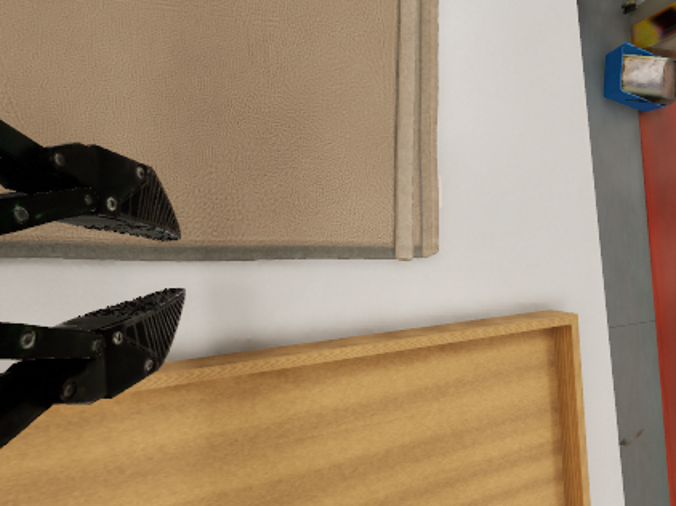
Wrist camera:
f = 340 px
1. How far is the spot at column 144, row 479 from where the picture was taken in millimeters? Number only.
207
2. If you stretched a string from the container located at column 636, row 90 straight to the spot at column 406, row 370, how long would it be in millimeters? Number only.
1881
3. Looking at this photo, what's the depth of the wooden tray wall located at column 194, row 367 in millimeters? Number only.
206
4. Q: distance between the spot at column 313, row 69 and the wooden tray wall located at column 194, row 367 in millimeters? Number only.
228
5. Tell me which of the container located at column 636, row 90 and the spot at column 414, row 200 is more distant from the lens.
container located at column 636, row 90
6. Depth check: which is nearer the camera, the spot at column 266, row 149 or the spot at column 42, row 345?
spot at column 42, row 345
